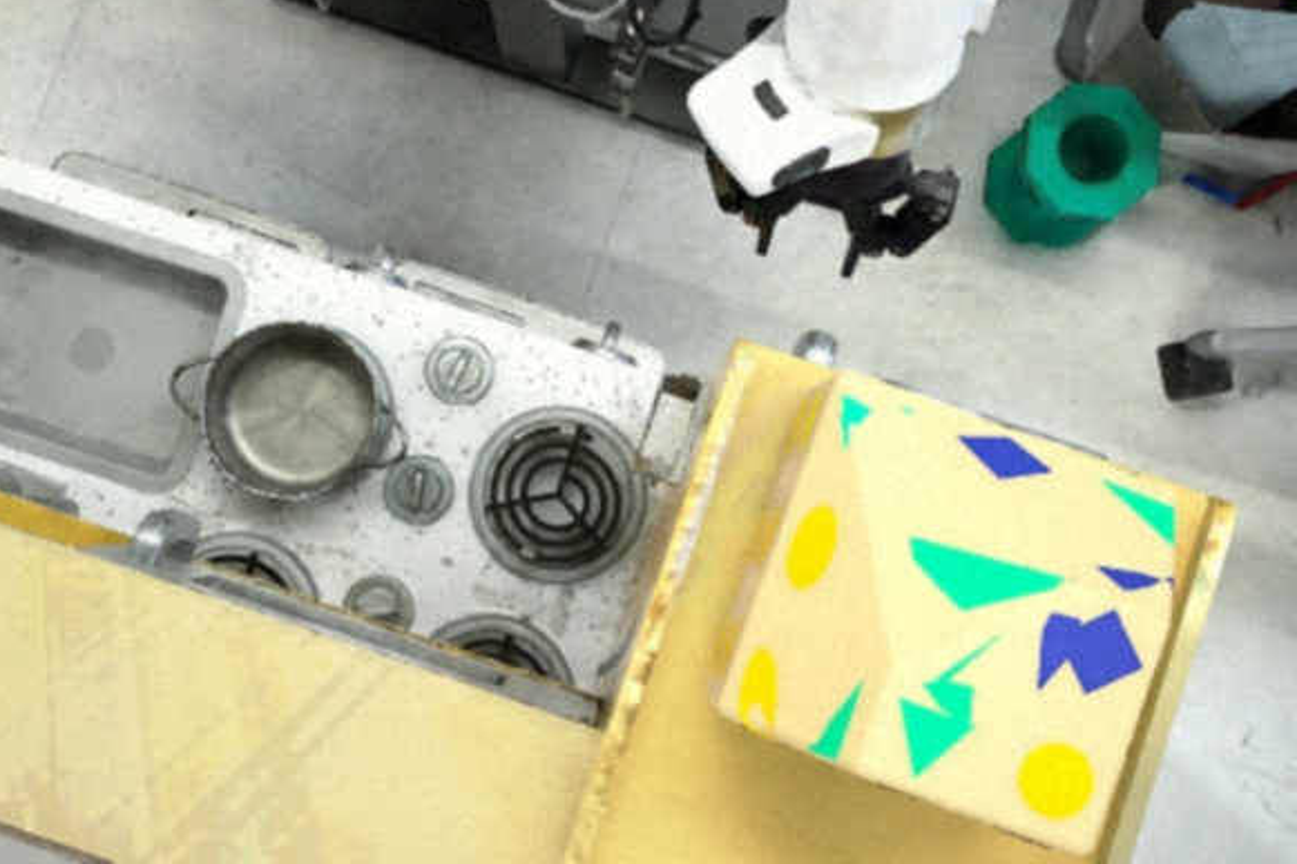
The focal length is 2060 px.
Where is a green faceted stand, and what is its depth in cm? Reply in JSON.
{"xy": [1079, 179], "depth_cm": 200.2}
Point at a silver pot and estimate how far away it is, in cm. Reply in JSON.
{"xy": [306, 402], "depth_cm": 155.0}
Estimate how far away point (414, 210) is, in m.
2.156
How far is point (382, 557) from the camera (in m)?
1.559
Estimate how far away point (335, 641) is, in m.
1.136
